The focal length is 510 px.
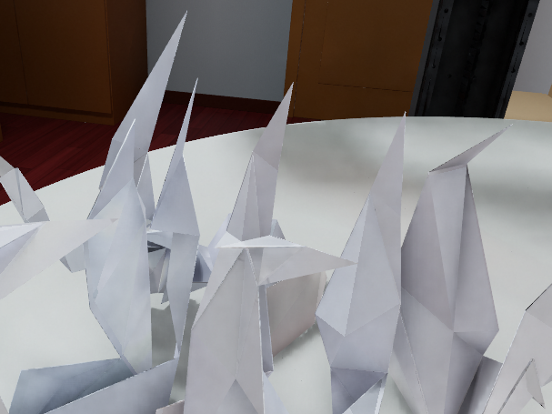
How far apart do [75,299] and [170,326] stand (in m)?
0.04

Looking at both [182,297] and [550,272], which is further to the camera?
[550,272]

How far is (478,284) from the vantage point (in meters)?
0.15

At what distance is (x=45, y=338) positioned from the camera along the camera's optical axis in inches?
6.81

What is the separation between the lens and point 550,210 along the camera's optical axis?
30.9cm

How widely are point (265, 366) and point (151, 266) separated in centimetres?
6.7

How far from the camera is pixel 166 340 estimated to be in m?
0.18

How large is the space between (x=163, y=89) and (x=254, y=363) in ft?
0.34

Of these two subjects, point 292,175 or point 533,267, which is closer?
point 533,267

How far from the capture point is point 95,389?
137mm

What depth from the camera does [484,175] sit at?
0.35 metres

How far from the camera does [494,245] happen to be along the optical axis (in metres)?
0.27

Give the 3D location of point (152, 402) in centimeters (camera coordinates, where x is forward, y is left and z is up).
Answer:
(13.4, 3.4, -5.3)

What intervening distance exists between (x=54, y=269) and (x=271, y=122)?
0.440 feet

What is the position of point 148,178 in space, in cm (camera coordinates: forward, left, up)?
(17.0, 4.4, 1.0)

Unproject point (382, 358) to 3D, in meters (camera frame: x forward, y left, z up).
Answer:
(0.136, -0.028, -0.040)

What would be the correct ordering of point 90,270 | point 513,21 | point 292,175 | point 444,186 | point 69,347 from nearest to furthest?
point 90,270 < point 444,186 < point 69,347 < point 292,175 < point 513,21

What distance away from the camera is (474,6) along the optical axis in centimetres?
81.6

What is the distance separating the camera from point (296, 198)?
0.29 metres

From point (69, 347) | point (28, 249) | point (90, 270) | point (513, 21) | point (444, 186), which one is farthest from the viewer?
point (513, 21)

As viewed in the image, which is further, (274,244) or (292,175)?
(292,175)

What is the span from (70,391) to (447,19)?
79.4cm

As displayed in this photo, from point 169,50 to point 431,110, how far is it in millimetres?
786
